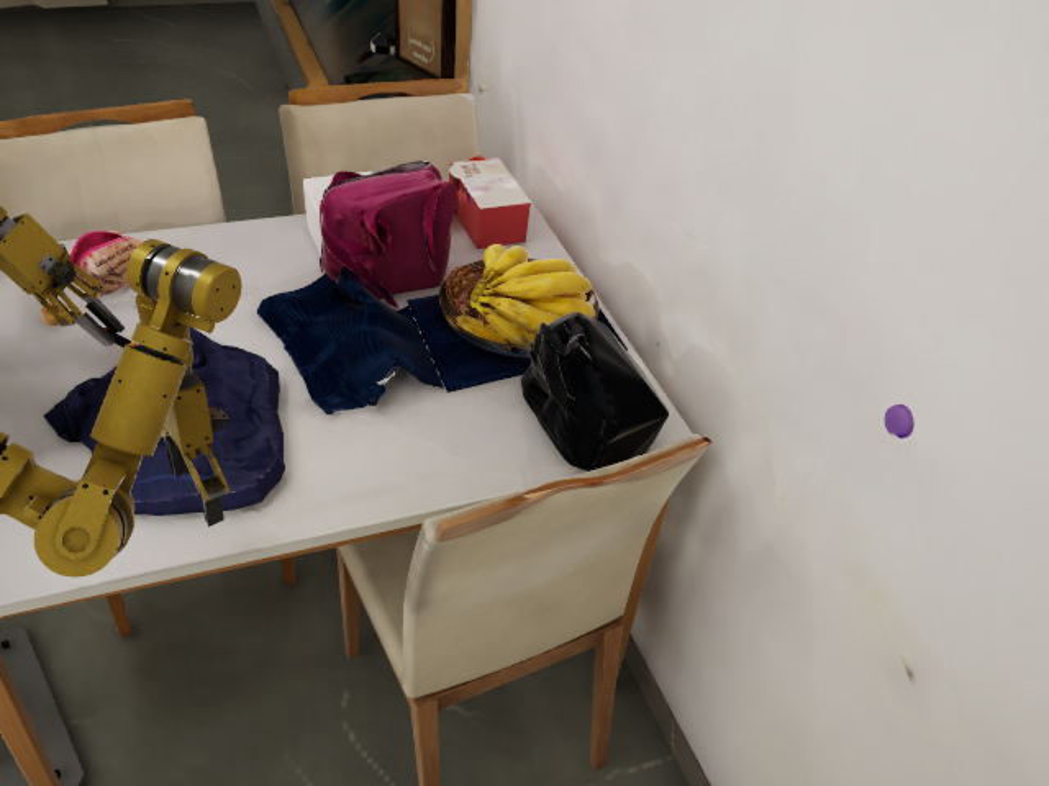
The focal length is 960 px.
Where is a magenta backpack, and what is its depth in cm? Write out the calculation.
Position in the image: (374, 208)
Endpoints: (388, 169), (388, 302)
Size in the image = 302 - 169 = 133 px
Real size ≈ 25.1 cm
Distance from the camera = focal length × real size / size in the image = 960 × 25.1 / 133 = 181.2 cm
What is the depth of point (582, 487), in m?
1.281
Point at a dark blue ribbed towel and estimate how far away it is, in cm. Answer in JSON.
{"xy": [322, 323], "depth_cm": 172.4}
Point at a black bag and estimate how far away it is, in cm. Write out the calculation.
Position in the image: (577, 395)
Endpoints: (539, 421), (635, 360)
Size in the image = √((635 - 539)² + (421 - 360)²) = 114 px
Real size ≈ 19.2 cm
Distance from the camera = focal length × real size / size in the image = 960 × 19.2 / 114 = 161.7 cm
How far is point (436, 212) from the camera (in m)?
1.796
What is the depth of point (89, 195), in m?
1.955
